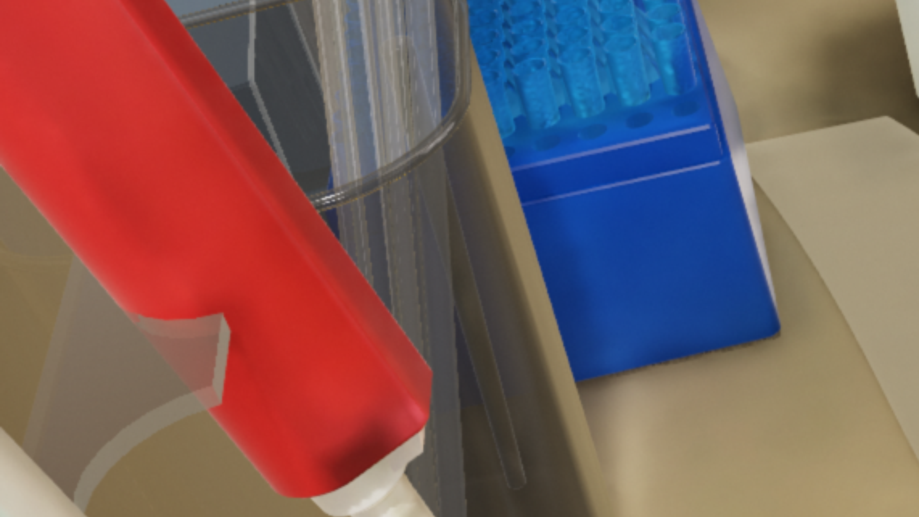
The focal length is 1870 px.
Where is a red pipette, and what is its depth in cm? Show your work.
Location: (139, 168)
Opposite edges: (214, 419), (380, 299)
Span in the image = √((380 − 214)² + (419 − 299)²) = 205 px
Physical span ≈ 2.8 cm
Depth = focal length × physical span ÷ span in the image = 1870 × 2.8 ÷ 205 = 25.5 cm
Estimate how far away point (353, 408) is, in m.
0.258
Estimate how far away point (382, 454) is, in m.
0.263
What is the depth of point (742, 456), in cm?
45.6
